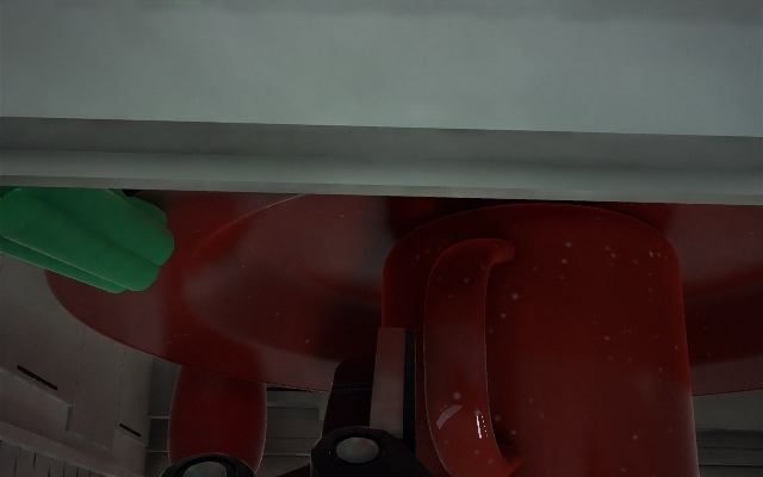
How much reach is still needed along the approach axis to get level with the spot at (51, 382)? In cm, please. Answer: That'd be 8.1 centimeters.
How far off are the gripper fingertips from the spot at (109, 335)? In cm, please. Answer: 16.0 centimeters.
In camera terms, does the TCP go up or down to point at the spot at (51, 382)? Answer: Direction: down.
Tell me the gap between the fingertips and the spot at (63, 386). In cm, please. Answer: About 17.2 centimeters straight-line.
Can you see if the spot at (51, 382) is left of the fingertips? Answer yes or no. Answer: Yes.
